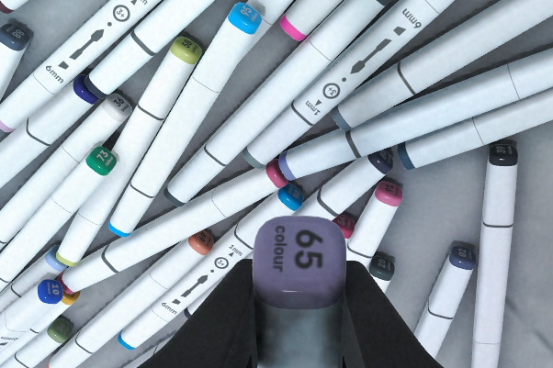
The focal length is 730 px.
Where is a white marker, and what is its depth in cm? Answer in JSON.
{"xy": [218, 54], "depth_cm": 30.4}
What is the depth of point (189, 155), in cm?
36.8
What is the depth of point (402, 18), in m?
0.302
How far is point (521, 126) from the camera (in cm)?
32.0
